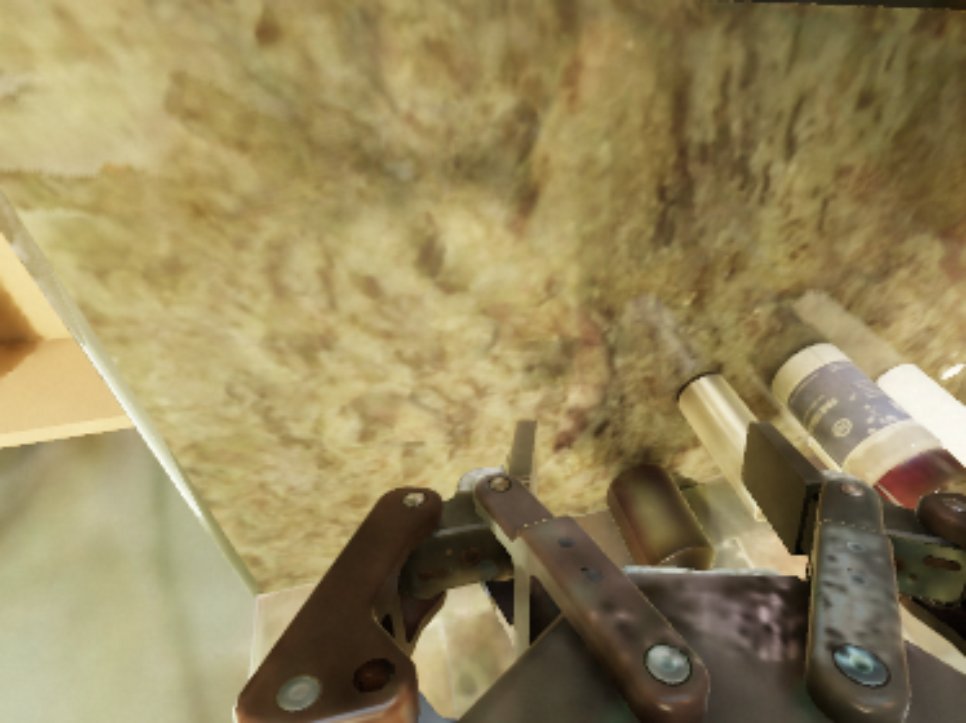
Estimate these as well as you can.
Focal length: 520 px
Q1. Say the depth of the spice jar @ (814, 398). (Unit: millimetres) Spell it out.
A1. two hundred ninety-two millimetres

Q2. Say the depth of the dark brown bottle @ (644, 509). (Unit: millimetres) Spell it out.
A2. three hundred eighteen millimetres

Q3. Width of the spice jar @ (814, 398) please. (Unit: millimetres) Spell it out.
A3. forty-five millimetres

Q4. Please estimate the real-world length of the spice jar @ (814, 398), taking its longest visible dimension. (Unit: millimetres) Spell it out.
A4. eighty millimetres

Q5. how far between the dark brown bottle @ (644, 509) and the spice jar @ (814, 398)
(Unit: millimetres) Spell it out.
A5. one hundred seventeen millimetres

